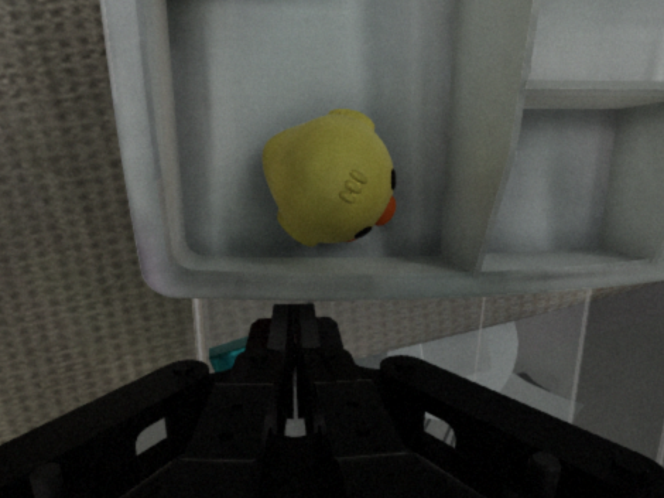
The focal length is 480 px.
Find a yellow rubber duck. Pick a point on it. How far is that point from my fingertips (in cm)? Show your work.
Where the fingertips would meet: at (294, 338), depth ≈ 16.0 cm
Yellow rubber duck: at (339, 203), depth ≈ 11.4 cm
Ahead = object depth - fingertip depth = 11.4 - 16.0 = -4.6 cm
Right of the fingertips ≈ 1.1 cm
Down from the fingertips ≈ -3.5 cm
Straight-line distance = √(ahead² + right² + down²) = √((-4.6)² + 1.1² + (-3.5)²) = 5.9 cm
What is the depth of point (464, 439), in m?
0.099
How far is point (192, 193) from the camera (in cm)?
14.0
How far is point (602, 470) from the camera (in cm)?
8.0
